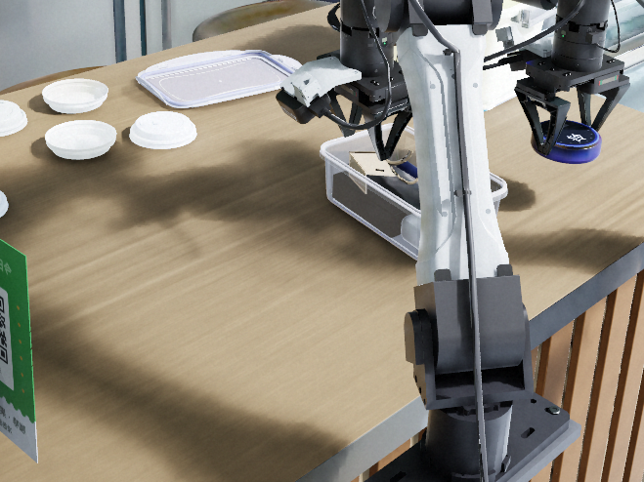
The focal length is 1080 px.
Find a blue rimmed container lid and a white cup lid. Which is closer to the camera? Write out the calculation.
Blue rimmed container lid: pixel (180, 80), depth ≈ 151.5 cm
White cup lid: pixel (164, 137), depth ≈ 132.3 cm
Depths: 132.3 < 151.5
Answer: white cup lid
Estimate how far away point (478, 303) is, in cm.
78.3
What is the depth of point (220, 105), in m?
1.451
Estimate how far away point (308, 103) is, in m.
1.096
